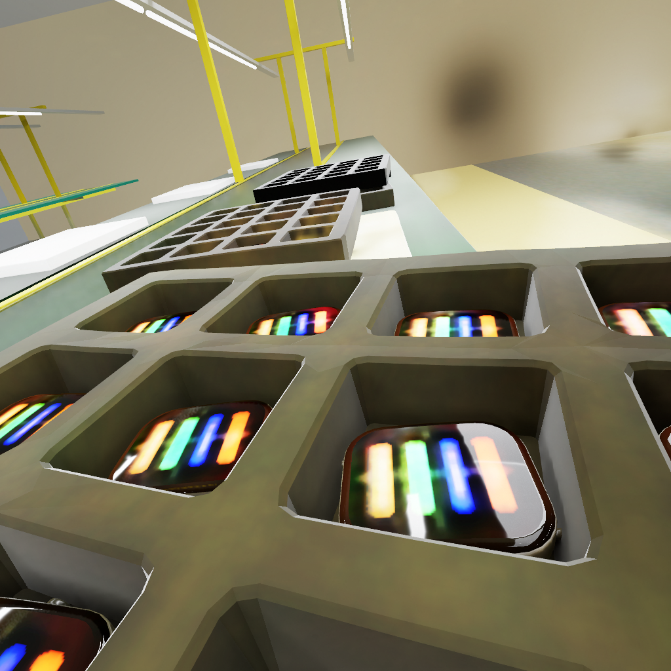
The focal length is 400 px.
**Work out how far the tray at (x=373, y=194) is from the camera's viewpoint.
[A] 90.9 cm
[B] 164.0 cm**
[A]

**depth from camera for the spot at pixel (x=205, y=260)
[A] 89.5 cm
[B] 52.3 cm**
[B]

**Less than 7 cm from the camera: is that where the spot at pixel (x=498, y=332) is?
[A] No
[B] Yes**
[A]

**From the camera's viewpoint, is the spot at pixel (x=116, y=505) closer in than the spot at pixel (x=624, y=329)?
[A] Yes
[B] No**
[A]

